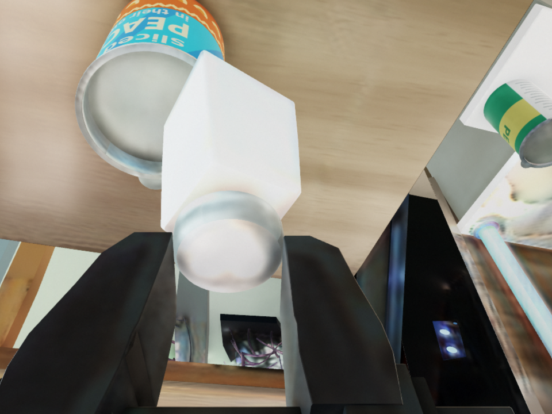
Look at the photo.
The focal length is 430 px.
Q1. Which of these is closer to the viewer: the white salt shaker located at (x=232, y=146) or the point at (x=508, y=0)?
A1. white salt shaker located at (x=232, y=146)

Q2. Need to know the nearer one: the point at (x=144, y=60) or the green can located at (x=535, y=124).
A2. point at (x=144, y=60)

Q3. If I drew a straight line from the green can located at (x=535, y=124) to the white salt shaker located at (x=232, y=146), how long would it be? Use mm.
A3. 413

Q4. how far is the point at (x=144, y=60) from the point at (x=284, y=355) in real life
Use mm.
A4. 140

